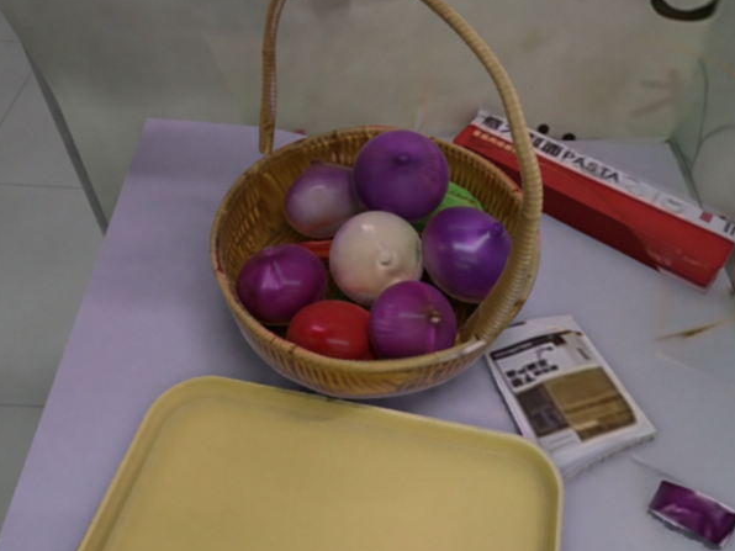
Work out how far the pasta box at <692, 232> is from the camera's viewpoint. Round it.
about 62 cm
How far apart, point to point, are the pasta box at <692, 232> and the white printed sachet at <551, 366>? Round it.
about 20 cm
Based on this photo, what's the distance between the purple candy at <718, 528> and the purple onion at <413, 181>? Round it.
about 34 cm
